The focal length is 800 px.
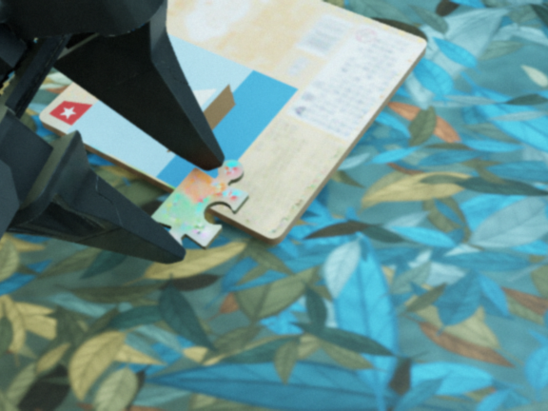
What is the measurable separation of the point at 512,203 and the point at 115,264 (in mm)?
180

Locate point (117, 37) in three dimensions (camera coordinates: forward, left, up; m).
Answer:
(0.285, 0.056, 0.060)

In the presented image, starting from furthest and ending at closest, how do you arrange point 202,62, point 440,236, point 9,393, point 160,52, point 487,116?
point 202,62
point 487,116
point 440,236
point 9,393
point 160,52

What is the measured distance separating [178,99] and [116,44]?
3.0 cm

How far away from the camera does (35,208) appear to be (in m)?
0.226

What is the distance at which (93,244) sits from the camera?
284 mm

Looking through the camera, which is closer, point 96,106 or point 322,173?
point 322,173

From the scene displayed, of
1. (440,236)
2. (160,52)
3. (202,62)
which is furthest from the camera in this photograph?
(202,62)

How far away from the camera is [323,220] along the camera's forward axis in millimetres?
360

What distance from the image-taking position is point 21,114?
25.4 cm

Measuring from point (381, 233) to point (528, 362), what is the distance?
0.082 meters

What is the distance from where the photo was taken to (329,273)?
1.125 ft

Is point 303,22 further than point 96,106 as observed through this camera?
Yes

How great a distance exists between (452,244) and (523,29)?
14.1 cm

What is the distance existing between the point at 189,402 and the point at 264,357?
0.114 feet

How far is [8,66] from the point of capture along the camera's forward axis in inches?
8.82

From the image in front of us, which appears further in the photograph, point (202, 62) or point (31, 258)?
point (202, 62)

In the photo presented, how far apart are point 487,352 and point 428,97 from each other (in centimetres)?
14.0

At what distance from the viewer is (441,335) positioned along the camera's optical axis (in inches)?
12.69

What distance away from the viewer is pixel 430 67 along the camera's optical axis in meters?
0.411

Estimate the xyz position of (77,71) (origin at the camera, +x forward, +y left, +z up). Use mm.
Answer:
(306, 75, 51)

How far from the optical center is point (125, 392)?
0.318 metres

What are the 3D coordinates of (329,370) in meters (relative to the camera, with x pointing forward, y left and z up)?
(0.317, -0.022, -0.066)
